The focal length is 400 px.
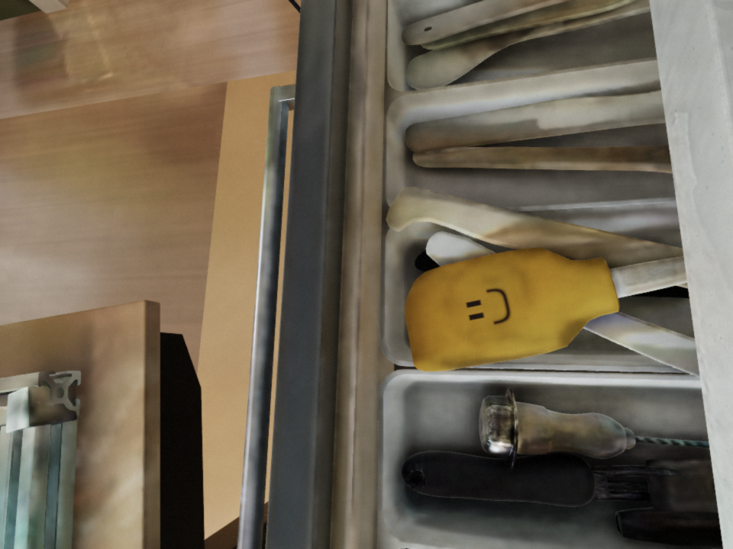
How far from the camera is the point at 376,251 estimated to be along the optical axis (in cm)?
25.4

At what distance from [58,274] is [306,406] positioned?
5.188 ft

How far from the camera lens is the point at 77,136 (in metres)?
1.508

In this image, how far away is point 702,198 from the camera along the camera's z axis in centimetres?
13.5

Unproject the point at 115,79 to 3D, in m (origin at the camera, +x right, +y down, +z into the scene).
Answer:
(-0.918, -0.716, 1.511)

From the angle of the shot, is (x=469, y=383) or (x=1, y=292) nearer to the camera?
(x=469, y=383)

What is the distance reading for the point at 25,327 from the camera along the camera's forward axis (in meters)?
0.405

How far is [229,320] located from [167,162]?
0.602 metres

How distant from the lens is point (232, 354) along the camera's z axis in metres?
1.162

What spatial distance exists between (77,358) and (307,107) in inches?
12.99

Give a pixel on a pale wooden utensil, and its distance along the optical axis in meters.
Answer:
(405, 207), 0.260 meters

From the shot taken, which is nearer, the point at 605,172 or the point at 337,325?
the point at 337,325

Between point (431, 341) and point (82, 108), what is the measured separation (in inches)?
71.29

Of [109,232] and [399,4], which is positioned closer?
[399,4]

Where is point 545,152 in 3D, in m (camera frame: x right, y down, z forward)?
(0.120, -0.082, 0.264)

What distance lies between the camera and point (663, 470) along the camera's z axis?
8.87 inches

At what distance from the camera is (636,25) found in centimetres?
28.8

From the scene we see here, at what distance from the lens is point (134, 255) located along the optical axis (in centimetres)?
132.7

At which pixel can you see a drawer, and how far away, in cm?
[316,314], 19.6 cm

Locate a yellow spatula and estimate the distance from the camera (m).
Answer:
(514, 309), 0.225 m
